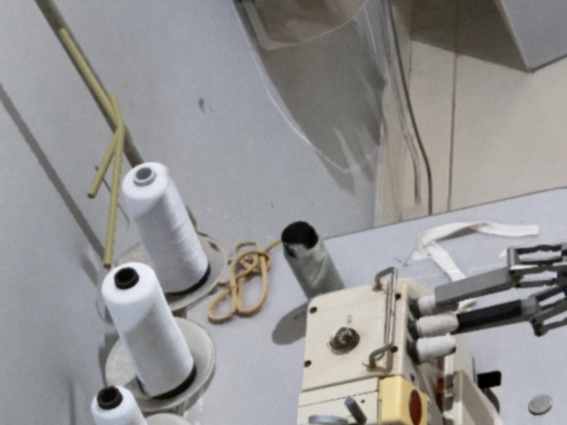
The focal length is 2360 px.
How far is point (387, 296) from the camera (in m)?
2.328
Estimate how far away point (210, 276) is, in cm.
258.6
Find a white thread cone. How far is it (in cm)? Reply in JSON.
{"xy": [173, 365], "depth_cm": 245.3}
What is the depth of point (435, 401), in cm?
235.2
